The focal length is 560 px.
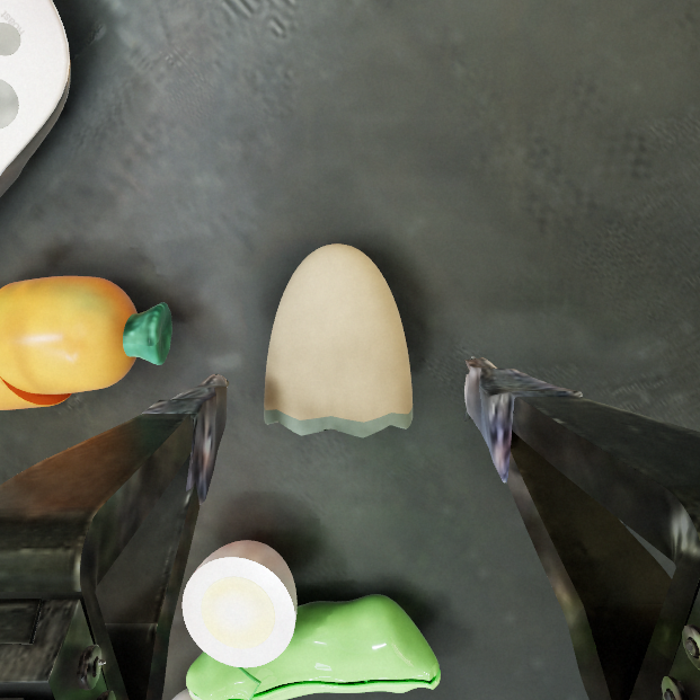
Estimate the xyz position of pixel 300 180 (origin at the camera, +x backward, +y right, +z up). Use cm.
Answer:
(-16.8, -1.6, 5.2)

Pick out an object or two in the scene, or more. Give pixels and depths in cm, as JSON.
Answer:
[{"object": "orange toy carrot", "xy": [23, 335], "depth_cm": 15.3}]

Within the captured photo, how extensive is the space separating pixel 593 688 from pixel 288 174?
140 mm

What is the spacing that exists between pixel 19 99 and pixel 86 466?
103mm

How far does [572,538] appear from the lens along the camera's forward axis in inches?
4.67

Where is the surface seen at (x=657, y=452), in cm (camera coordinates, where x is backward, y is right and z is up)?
(-9.4, 4.6, -1.5)

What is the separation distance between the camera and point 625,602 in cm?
11.0

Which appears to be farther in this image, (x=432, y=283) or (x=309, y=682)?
(x=309, y=682)

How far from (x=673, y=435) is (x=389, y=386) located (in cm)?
6.6

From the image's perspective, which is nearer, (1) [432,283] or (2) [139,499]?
(2) [139,499]

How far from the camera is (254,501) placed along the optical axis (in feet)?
0.695

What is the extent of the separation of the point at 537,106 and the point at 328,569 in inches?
6.86

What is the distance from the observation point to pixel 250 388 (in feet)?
0.639

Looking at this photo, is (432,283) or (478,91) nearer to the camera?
(478,91)

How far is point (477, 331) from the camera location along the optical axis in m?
0.184

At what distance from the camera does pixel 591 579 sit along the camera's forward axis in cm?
11.3

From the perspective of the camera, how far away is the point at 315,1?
15.0cm

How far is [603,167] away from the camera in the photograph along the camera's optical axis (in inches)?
6.49
